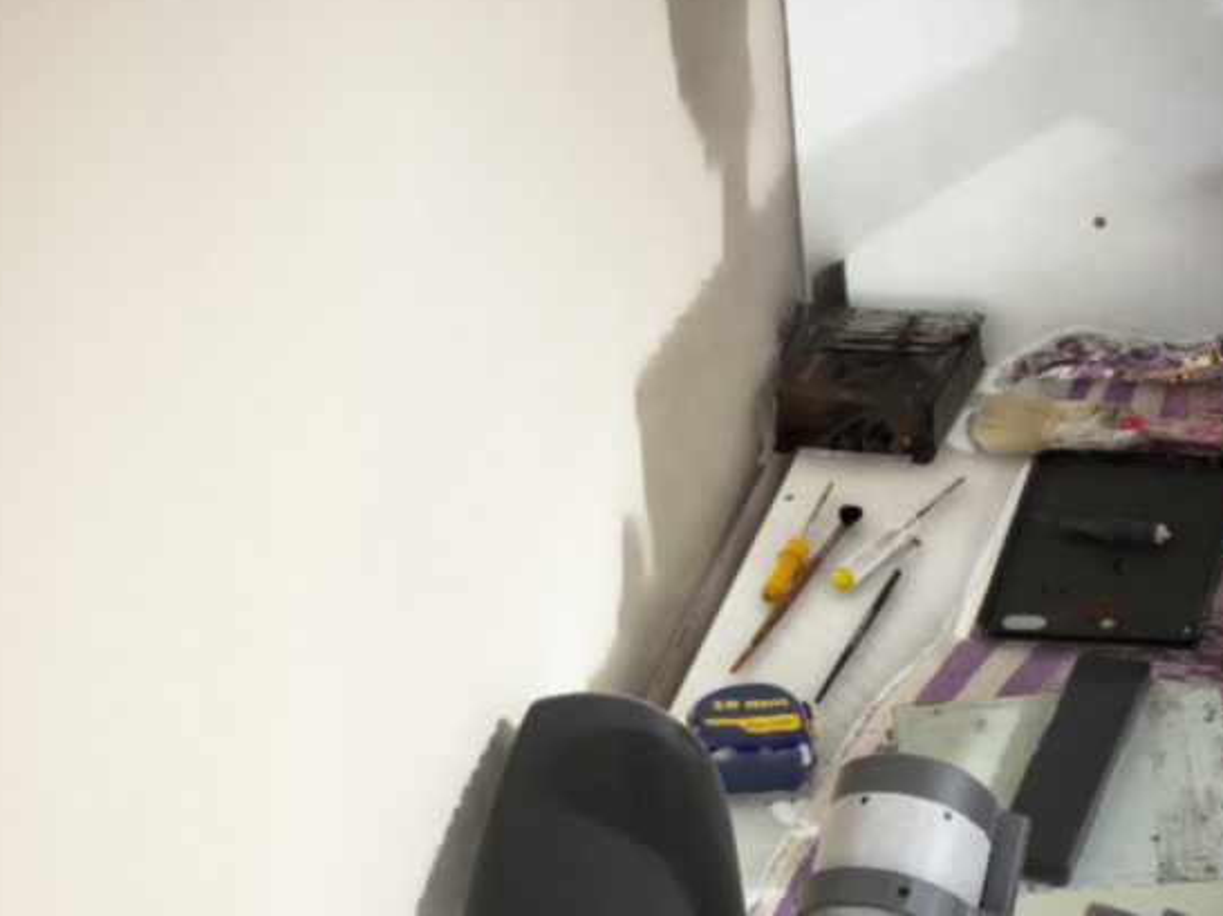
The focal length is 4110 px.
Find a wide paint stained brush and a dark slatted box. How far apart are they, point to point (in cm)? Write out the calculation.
Wide paint stained brush: at (1011, 426), depth ≈ 237.5 cm
Dark slatted box: at (865, 384), depth ≈ 239.6 cm
Gap in the image plane ≈ 8.6 cm
Depth gap = 239.6 − 237.5 = 2.1 cm
Straight-line distance = √(gap in the image plane² + depth gap²) = √(8.6² + 2.1²) = 8.9 cm
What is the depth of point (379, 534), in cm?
178.5
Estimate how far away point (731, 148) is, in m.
2.314
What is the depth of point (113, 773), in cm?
151.8
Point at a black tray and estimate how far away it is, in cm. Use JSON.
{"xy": [1177, 565], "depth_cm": 223.6}
